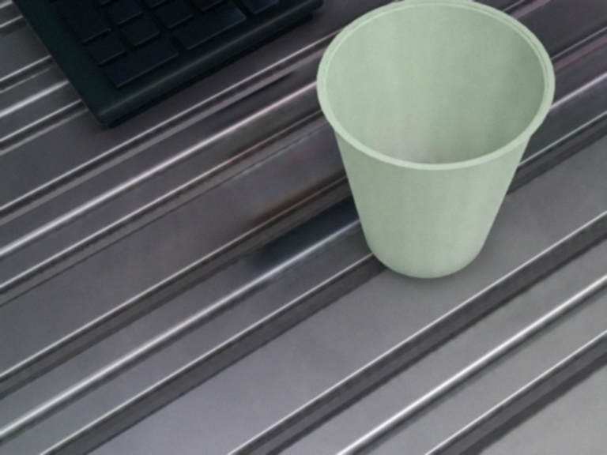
Operator: what's the real distance the spot at pixel (209, 403) to the spot at pixel (449, 174)
a: 7.6 cm
b: 22.3 cm
c: 13.0 cm
Robot: c
Operator: Please tell me the depth of the cup located at (452, 109) as seen from the camera.
a: 22.4 cm
b: 44.3 cm
c: 31.5 cm
Robot: c
Operator: Can you tell if the spot at pixel (242, 56) is closer to the camera than the spot at pixel (209, 403)?
a: No
b: Yes
Robot: a
